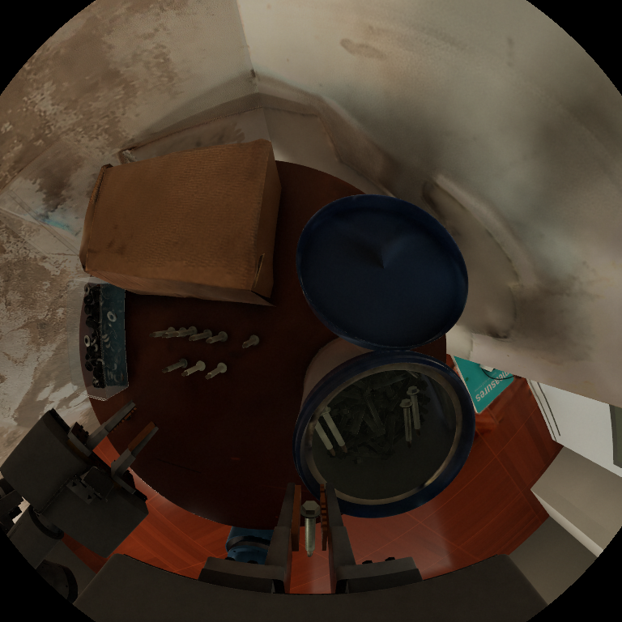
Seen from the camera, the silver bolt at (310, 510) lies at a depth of 11.0 cm.
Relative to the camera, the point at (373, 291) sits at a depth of 19.3 cm.
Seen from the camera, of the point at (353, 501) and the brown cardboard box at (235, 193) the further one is the brown cardboard box at (235, 193).
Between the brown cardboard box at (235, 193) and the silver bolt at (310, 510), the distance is 23.7 cm.
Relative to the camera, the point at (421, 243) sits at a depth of 21.1 cm.
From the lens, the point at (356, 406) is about 23.1 cm away.
